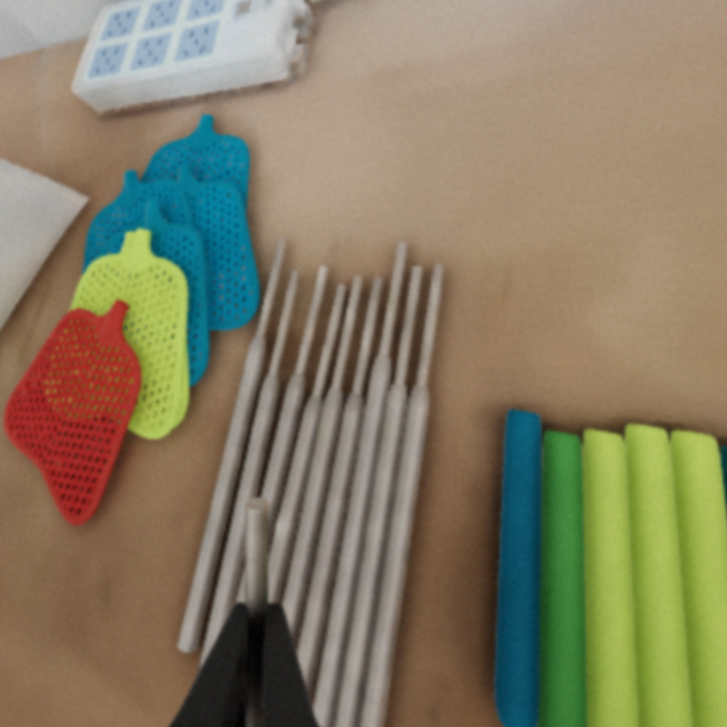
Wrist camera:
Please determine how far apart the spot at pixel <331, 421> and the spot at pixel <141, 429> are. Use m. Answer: roughly 0.114 metres
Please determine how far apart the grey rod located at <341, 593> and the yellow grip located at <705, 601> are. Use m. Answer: roughly 0.121 metres
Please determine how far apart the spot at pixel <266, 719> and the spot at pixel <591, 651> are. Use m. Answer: roughly 0.145 metres
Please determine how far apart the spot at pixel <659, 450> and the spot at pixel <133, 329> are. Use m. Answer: roughly 0.253 metres
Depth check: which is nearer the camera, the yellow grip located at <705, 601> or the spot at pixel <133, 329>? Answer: The yellow grip located at <705, 601> is closer to the camera.
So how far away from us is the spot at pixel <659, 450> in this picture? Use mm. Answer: I'd say 195 millimetres.
